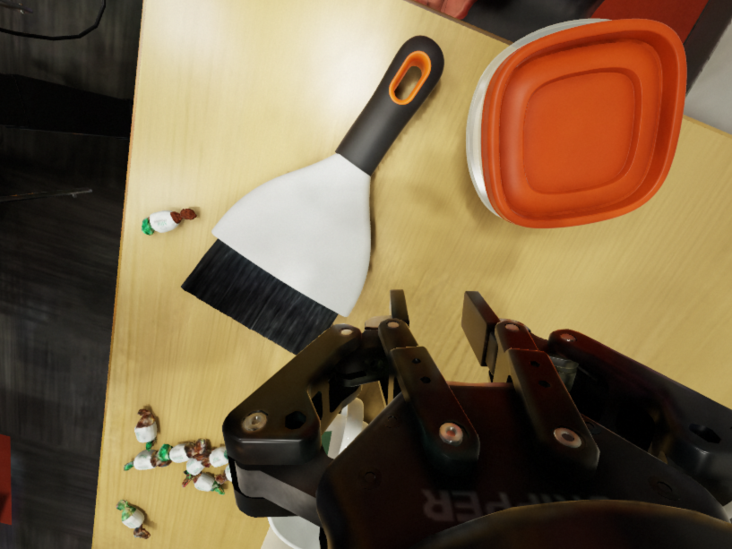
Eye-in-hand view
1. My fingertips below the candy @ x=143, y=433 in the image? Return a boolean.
false
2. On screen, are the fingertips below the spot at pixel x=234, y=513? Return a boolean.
false
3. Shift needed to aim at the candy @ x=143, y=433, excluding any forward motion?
left 30.0 centimetres / down 22.5 centimetres
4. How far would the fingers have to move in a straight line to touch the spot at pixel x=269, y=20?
around 25.5 centimetres
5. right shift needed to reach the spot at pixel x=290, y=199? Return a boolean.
false
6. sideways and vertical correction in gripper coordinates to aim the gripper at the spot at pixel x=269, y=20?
left 11.7 centimetres / up 18.0 centimetres
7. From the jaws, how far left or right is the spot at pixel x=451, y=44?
right 2.7 centimetres
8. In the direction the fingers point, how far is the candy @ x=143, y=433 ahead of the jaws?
around 11.9 centimetres
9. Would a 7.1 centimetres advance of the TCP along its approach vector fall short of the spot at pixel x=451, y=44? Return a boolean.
true
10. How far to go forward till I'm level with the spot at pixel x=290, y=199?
around 11.4 centimetres
